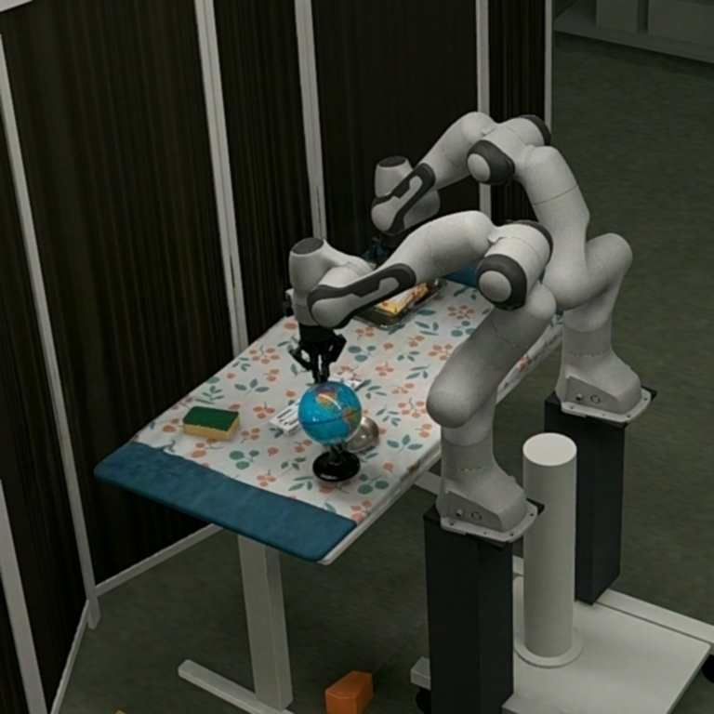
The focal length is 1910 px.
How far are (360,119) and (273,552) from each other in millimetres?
1384

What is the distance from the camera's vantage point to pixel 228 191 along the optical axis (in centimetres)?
469.8

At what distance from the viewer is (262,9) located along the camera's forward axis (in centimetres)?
476.5

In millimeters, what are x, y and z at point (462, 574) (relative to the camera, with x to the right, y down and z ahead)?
(231, 475, 4188)

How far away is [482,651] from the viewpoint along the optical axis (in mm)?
4296

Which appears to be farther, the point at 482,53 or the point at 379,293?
the point at 482,53

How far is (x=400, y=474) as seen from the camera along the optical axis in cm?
428.5

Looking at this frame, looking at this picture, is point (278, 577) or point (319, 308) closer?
point (319, 308)

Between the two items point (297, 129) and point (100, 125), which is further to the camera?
point (297, 129)

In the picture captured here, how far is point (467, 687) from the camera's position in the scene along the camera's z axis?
4.38m

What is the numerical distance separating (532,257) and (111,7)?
3.878 feet

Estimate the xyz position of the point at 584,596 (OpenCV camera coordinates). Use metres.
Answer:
(0.563, 0.593, 4.745)

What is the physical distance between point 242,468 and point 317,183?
121.2cm

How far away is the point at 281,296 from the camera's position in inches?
204.18

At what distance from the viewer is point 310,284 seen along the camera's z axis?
398.3cm

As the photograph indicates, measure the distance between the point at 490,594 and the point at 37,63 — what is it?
1534 mm

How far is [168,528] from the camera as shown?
5066 mm
